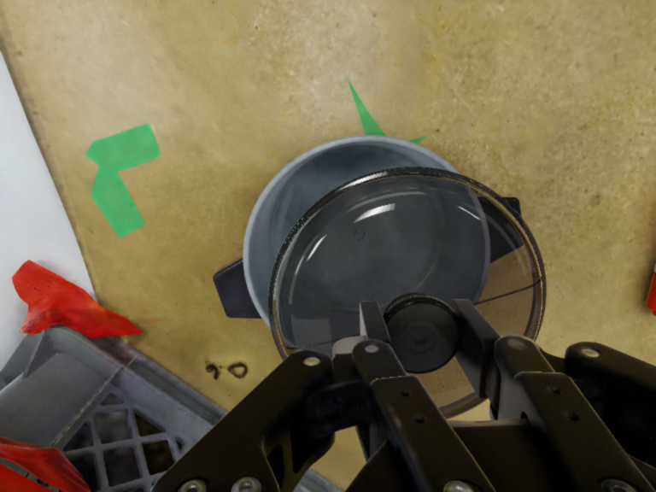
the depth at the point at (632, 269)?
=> It's about 0.268 m away.
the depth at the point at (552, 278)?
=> It's about 0.270 m away.
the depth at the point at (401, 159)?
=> It's about 0.243 m away.
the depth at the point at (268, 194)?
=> It's about 0.196 m away.
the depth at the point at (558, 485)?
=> It's about 0.074 m away.
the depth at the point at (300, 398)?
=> It's about 0.103 m away.
